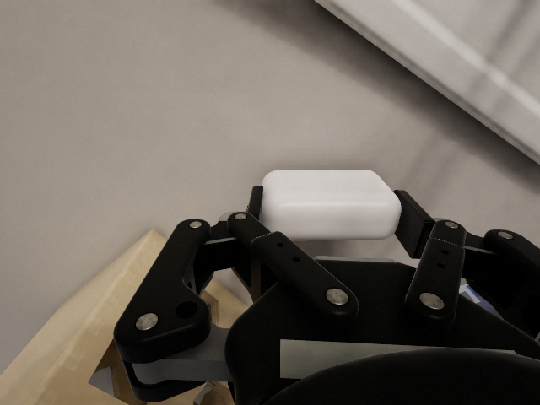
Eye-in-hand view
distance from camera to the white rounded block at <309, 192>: 5.8 inches
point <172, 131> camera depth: 7.3 inches
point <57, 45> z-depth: 6.4 inches
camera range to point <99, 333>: 5.6 inches
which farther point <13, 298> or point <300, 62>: point <13, 298>
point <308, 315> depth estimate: 3.0 inches
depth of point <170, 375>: 2.9 inches
